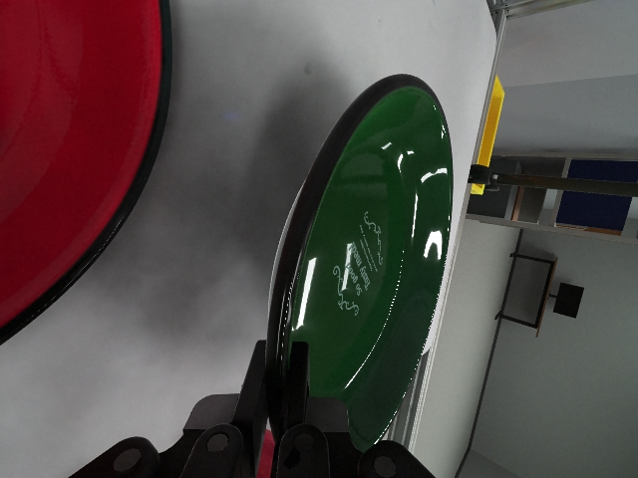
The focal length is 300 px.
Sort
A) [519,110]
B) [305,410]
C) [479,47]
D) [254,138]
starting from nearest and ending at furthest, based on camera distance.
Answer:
[305,410] → [254,138] → [479,47] → [519,110]

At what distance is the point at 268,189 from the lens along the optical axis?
20.3 centimetres

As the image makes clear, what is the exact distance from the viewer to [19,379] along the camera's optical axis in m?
0.123

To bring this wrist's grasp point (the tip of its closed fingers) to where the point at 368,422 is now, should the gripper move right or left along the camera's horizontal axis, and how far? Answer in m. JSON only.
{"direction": "right", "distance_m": 0.047}

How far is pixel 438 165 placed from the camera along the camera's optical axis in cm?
22.8

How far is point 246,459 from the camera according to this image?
0.081 m

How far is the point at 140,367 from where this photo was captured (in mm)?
160

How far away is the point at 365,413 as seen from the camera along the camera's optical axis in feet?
0.678

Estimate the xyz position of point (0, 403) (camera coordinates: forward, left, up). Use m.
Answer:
(0.120, 0.127, -0.066)

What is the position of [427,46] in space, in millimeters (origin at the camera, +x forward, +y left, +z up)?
(337, -121, 216)

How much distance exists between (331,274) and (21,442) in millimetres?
154

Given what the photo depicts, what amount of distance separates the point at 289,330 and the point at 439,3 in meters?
0.408

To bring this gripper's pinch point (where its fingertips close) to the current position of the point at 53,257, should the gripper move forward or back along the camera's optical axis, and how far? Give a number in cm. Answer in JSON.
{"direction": "back", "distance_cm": 2.0}

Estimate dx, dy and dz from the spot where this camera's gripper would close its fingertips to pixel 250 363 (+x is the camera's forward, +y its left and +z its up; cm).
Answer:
(-1.7, 0.9, 0.6)

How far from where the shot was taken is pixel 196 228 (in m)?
0.169

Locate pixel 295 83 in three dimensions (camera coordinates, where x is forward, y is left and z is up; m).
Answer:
(0.202, 0.016, 0.105)

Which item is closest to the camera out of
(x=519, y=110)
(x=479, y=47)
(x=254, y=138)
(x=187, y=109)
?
(x=187, y=109)

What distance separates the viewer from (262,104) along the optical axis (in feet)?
0.609

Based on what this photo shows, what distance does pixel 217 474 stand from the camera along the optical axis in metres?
0.066

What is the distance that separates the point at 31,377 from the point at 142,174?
99mm

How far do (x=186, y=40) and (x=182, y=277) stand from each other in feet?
0.395

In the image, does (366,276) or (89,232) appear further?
(366,276)

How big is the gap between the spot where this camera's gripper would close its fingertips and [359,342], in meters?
0.109

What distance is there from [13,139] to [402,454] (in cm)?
15.7

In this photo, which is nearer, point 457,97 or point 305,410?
point 305,410

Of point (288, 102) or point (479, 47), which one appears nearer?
point (288, 102)

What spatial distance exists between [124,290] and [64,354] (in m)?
0.034
